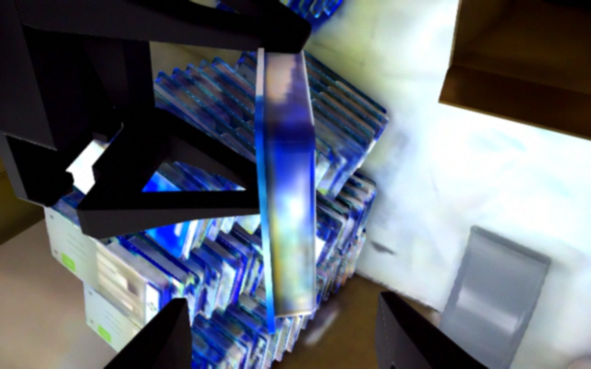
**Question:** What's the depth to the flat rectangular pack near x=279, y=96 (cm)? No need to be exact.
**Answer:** The depth is 14 cm.

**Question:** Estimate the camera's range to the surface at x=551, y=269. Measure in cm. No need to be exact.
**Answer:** Its depth is about 52 cm.

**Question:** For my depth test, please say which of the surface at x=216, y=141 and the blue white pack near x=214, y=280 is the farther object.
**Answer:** The blue white pack near x=214, y=280 is the farther one.

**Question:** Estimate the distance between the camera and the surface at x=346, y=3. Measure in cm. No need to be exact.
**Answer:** Depth: 51 cm.

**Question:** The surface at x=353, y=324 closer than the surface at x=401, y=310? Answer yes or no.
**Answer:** no

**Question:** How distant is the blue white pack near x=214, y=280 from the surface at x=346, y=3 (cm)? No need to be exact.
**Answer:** Somewhere around 28 cm.

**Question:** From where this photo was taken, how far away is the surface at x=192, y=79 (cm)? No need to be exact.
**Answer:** It's about 48 cm away.

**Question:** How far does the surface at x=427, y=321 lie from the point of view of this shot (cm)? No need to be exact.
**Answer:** It's roughly 10 cm from the lens.

